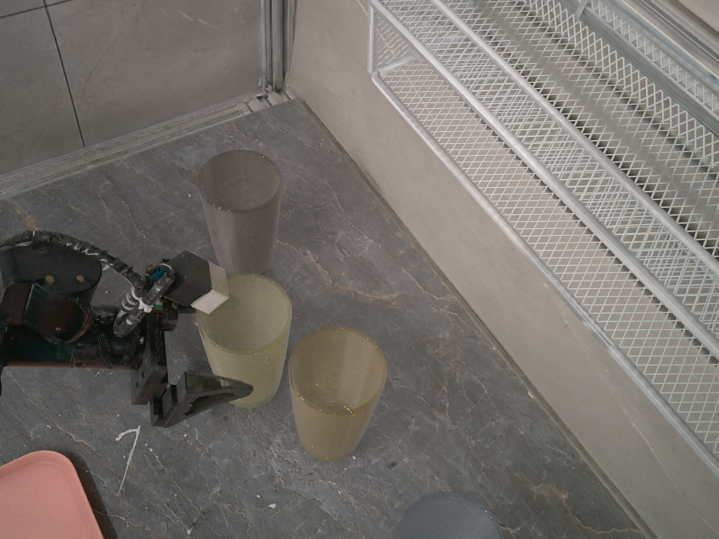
Quick sanity check: the spot at pixel [571, 324] more than 0.3 metres out from the camera? Answer in JSON. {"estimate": true}
The dark grey glass located at [235, 185] is how far from the camera in m? Answer in JSON. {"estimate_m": 0.801}
how far between the white basket located at [605, 236] and the tall amber glass located at [335, 417]
In m, please. Answer in JSON. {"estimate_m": 0.281}
What depth does the camera see the tall amber glass located at [335, 417] at in m? Answer in JSON. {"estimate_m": 0.611}
How far away does the spot at pixel [486, 336] sit from the point where this was shot in m? Answer in JSON. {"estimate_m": 0.823}
depth from camera for the white basket located at [605, 236]
In m, please. Answer in JSON. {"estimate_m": 0.433}
Can you tell how far the spot at pixel [666, 302] is from the camera in m? Answer in JSON. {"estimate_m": 0.410}
